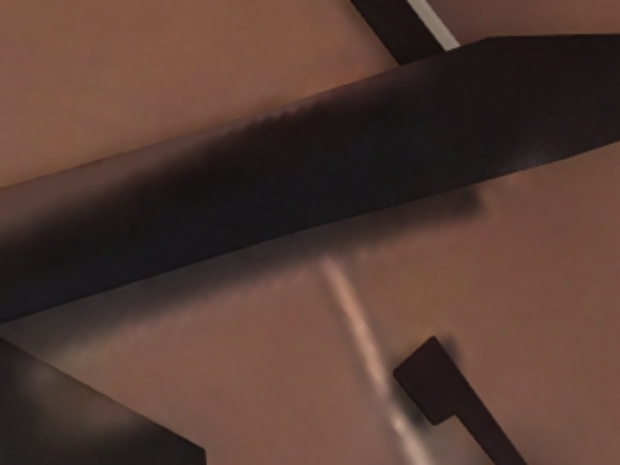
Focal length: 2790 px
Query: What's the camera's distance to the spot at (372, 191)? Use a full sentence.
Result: The estimated depth of the spot at (372, 191) from the camera is 0.607 meters.
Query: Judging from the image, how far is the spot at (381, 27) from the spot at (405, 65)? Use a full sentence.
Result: Measured in 3D, the distance from the spot at (381, 27) to the spot at (405, 65) is 0.010 meters.
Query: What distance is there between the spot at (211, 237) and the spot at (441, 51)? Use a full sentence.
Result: The distance separating the spot at (211, 237) and the spot at (441, 51) is roughly 0.087 meters.
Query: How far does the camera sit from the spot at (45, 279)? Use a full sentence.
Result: In camera coordinates, the spot at (45, 279) has a depth of 0.549 meters.
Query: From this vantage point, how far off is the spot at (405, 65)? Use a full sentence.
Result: The spot at (405, 65) appears at a camera distance of 0.623 meters.
